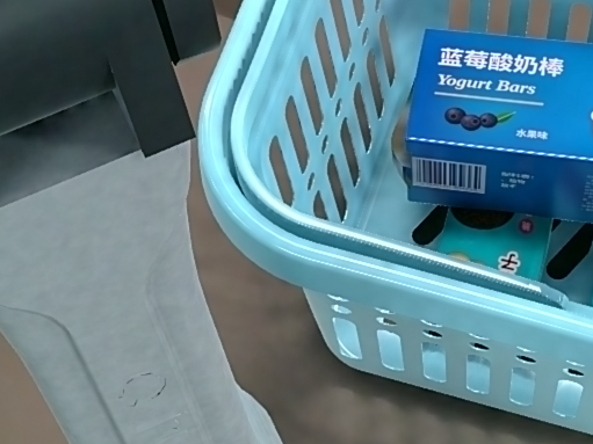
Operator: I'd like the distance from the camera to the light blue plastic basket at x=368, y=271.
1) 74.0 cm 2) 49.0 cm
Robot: 2) 49.0 cm
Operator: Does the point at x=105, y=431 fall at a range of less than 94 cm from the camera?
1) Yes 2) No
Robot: 1) Yes
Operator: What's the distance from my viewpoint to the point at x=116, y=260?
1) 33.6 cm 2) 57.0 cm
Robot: 1) 33.6 cm
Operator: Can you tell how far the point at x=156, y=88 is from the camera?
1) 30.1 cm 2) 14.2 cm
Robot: 1) 30.1 cm
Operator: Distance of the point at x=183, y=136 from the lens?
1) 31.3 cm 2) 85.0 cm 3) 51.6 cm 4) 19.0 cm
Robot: 1) 31.3 cm
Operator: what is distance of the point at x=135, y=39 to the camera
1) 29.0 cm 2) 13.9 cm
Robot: 1) 29.0 cm
